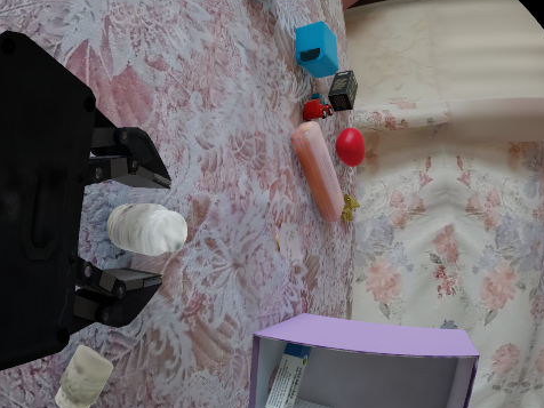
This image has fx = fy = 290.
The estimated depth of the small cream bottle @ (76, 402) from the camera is 10.9 cm.
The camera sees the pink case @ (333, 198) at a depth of 40.5 cm.
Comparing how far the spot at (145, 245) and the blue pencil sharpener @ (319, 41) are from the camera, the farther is the blue pencil sharpener @ (319, 41).
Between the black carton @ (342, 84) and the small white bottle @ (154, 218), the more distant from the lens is the black carton.
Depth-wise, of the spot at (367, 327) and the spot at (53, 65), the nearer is the spot at (53, 65).
